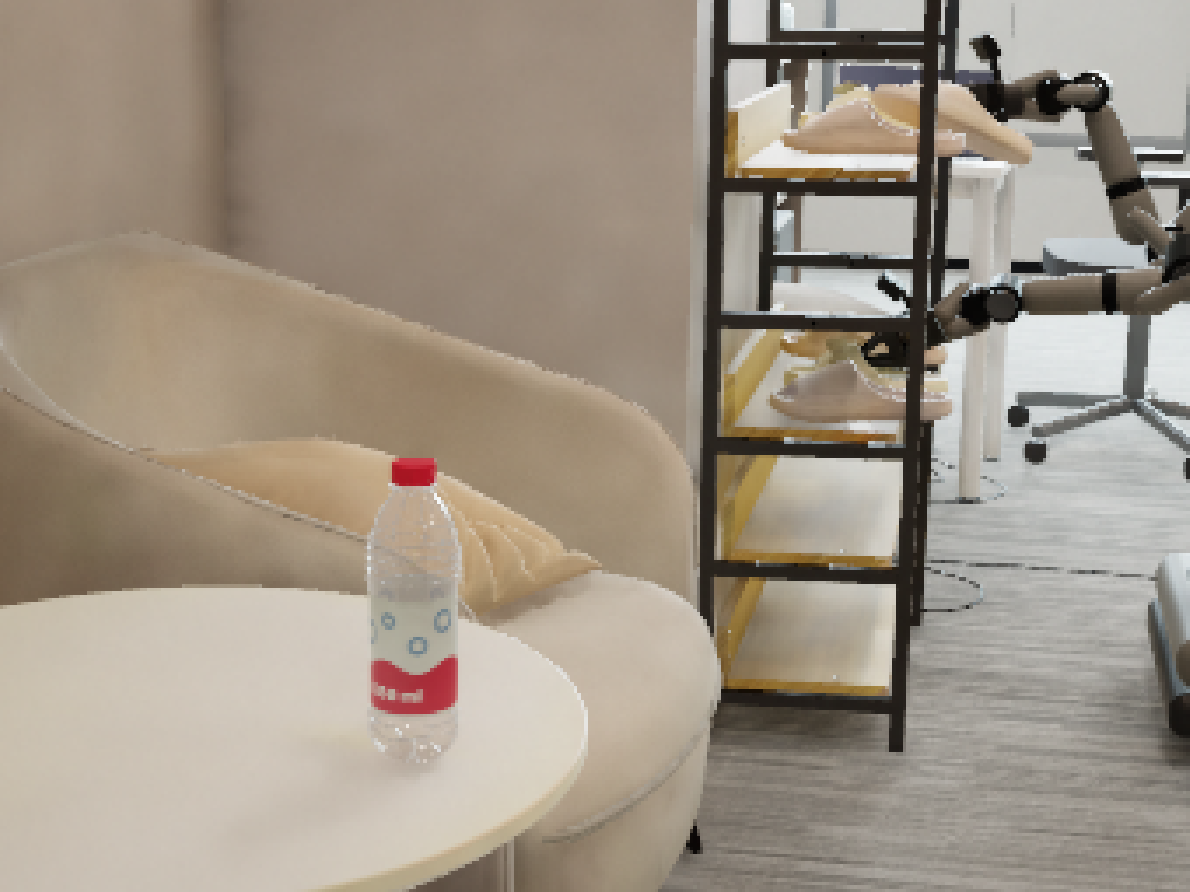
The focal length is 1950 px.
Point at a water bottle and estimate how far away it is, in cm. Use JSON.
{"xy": [400, 704], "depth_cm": 133.1}
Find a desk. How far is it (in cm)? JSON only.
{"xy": [981, 344], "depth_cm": 414.9}
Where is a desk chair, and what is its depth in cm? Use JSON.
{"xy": [1135, 372], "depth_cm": 466.8}
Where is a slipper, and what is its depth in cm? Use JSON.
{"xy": [866, 134], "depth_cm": 284.4}
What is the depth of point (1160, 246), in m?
3.037
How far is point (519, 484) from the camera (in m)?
2.454
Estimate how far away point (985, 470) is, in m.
4.489
